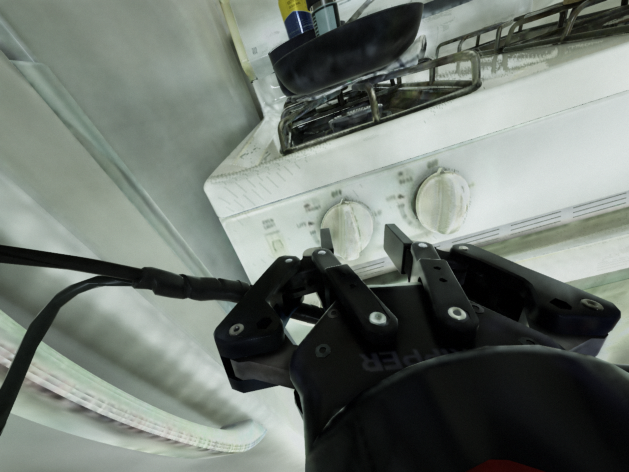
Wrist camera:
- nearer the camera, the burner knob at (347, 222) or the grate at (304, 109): the burner knob
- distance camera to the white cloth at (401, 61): 26cm
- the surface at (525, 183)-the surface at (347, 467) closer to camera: the surface at (347, 467)
